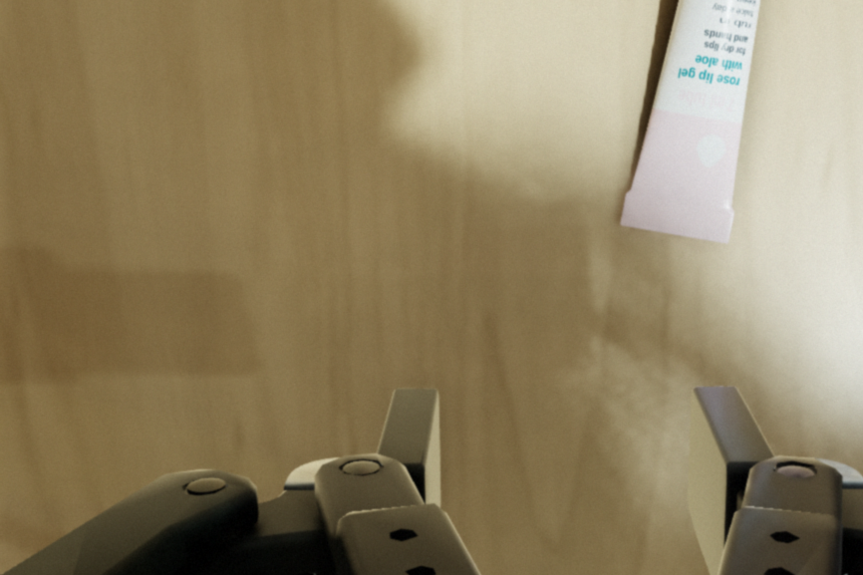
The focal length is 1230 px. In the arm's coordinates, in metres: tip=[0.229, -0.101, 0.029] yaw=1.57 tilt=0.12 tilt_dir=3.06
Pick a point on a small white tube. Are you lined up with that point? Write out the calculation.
Small white tube: pixel (689, 143)
Where the gripper would land: (547, 373)
Offset right in the image: about 0.029 m
Offset up in the image: about 0.050 m
Image right, in the arm's axes = (cos(yaw), sin(yaw)) = (cos(1.57), sin(1.57)) = (0.001, 1.000)
Image up, in the arm's axes = (-sin(yaw), cos(yaw)) = (-1.000, 0.001)
Move = offset right * image right + offset up * image up = 0.029 * (0.001, 1.000) + 0.050 * (-1.000, 0.001) = (-0.050, 0.029) m
Goal = tip + move = (0.229, -0.101) + (-0.050, 0.029) = (0.179, -0.072) m
Distance to move = sqrt((-0.050)^2 + 0.029^2) = 0.058 m
Lined up (within 0.02 m)? 0.058 >= 0.02, so no
